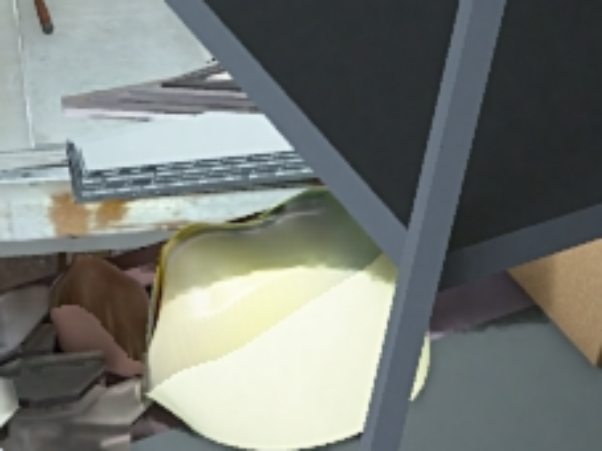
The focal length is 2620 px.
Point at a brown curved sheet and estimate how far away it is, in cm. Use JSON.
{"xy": [107, 324], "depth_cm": 218.4}
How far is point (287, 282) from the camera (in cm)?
217.6
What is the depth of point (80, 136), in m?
2.14
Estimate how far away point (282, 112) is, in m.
1.31
